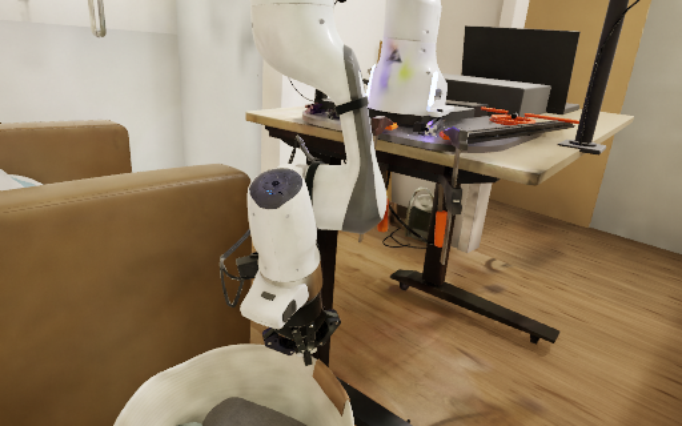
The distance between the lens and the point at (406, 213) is 8.1 ft.
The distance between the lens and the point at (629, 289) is 7.1 ft.
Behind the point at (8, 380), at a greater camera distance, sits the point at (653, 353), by 3.0 ft.
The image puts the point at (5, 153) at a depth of 4.0 ft.
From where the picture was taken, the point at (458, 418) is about 4.3 ft away.
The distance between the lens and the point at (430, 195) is 7.7 ft.
